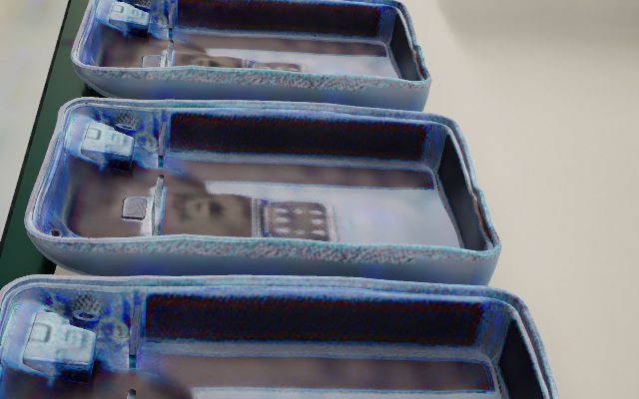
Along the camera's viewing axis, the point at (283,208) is 9.9 in out.
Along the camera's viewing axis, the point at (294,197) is 10.1 in out.
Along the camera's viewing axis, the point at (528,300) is 9.1 in out.
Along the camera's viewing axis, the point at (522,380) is 7.6 in out.
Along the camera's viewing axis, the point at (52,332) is 7.4 in out.
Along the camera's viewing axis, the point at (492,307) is 8.0 in out.
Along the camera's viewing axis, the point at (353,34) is 13.5 in out.
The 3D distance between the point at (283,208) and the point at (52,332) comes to 3.1 in.
